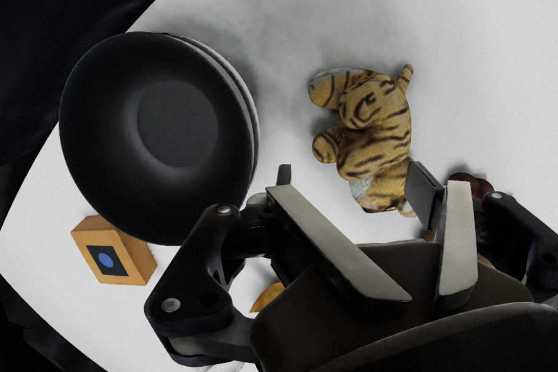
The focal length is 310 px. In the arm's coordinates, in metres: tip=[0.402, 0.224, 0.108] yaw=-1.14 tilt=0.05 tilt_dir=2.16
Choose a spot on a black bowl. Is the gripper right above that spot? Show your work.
Black bowl: pixel (144, 143)
Going straight down, the gripper lands at: (334, 117)
Error right in the image ≈ -0.184 m
Error up in the image ≈ -0.019 m
Image right, in the arm's axes = (cos(yaw), sin(yaw)) = (cos(-1.14), sin(-1.14)) = (0.418, -0.909)
Image up, in the arm's axes = (-sin(yaw), cos(yaw)) = (0.909, 0.418)
Move = error right · image right + error up · image up = -0.184 · (0.418, -0.909) + (-0.019) · (0.909, 0.418) = (-0.094, 0.159) m
New position = tip + move = (0.402, 0.224) + (-0.094, 0.159) = (0.308, 0.383) m
Length of the move = √((-0.094)² + 0.159²) = 0.185 m
Lined up (within 0.02 m)? 0.185 ≥ 0.02, so no
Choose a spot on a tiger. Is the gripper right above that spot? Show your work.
Tiger: pixel (383, 149)
Going straight down, the gripper lands at: (334, 117)
Error right in the image ≈ 0.032 m
Error up in the image ≈ -0.006 m
Image right, in the arm's axes = (cos(yaw), sin(yaw)) = (cos(-1.14), sin(-1.14)) = (0.418, -0.909)
Image up, in the arm's axes = (-sin(yaw), cos(yaw)) = (0.909, 0.418)
Move = error right · image right + error up · image up = 0.032 · (0.418, -0.909) + (-0.006) · (0.909, 0.418) = (0.008, -0.032) m
New position = tip + move = (0.402, 0.224) + (0.008, -0.032) = (0.410, 0.192) m
Length of the move = √(0.008² + (-0.032)²) = 0.033 m
Lined up (within 0.02 m)? 0.033 ≥ 0.02, so no
